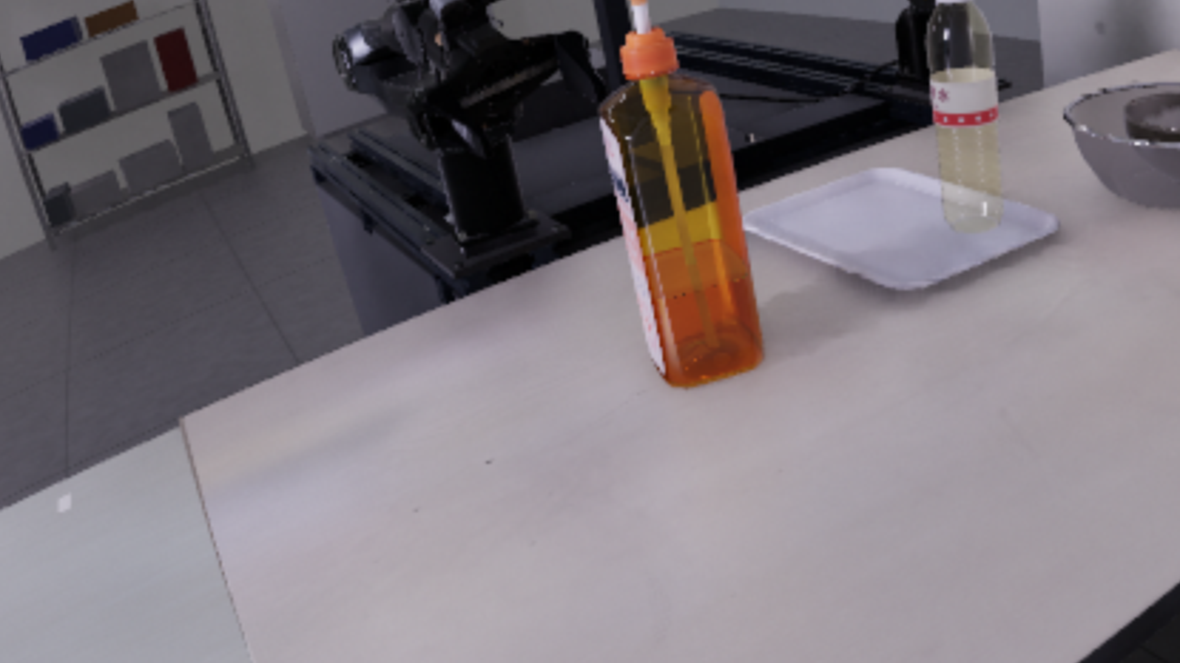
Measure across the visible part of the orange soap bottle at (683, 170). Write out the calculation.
True size ≈ 8.0 cm
Endpoints: (614, 185), (733, 160)
Size in pixels = √((733 - 614)² + (185 - 160)²) = 122 px
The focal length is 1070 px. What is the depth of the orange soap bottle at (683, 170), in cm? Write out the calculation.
Depth = focal length × true size / size in pixels = 1070 × 8.0 / 122 = 70.2 cm
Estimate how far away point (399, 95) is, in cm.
105.5
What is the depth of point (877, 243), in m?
0.916
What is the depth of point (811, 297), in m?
0.848
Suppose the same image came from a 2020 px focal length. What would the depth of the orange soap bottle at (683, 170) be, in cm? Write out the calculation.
Depth = focal length × true size / size in pixels = 2020 × 8.0 / 122 = 132.5 cm
